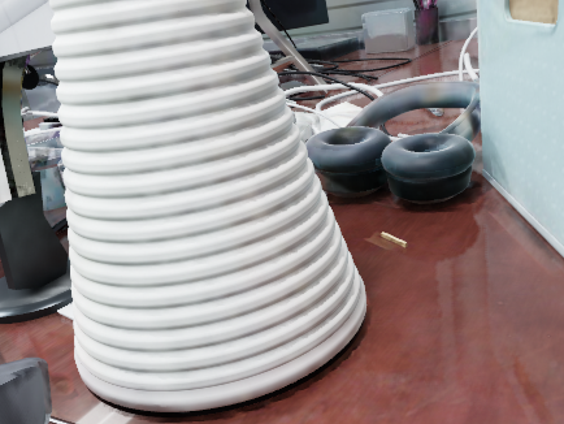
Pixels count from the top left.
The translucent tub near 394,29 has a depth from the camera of 153.8 centimetres.
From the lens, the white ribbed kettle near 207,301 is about 27.2 centimetres away.
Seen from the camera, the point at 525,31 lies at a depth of 38.0 centimetres.
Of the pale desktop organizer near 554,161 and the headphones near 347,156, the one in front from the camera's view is the pale desktop organizer.
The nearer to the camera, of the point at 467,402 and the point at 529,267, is the point at 467,402.
